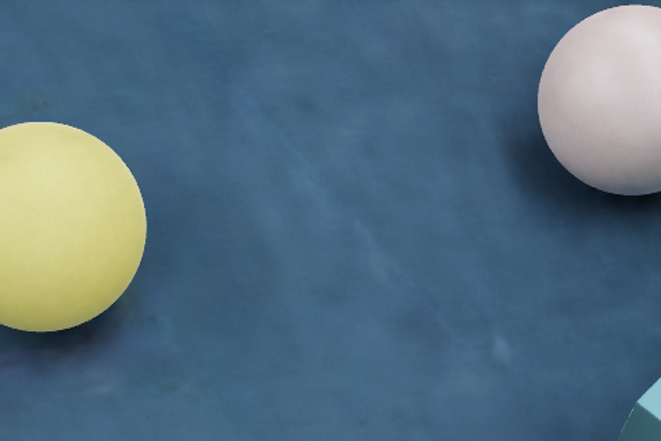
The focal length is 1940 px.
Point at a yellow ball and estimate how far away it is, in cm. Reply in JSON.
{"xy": [60, 233], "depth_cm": 55.3}
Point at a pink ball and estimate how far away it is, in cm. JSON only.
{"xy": [629, 122], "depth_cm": 62.4}
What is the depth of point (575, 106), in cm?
63.2
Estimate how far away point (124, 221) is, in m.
0.57
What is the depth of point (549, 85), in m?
0.64
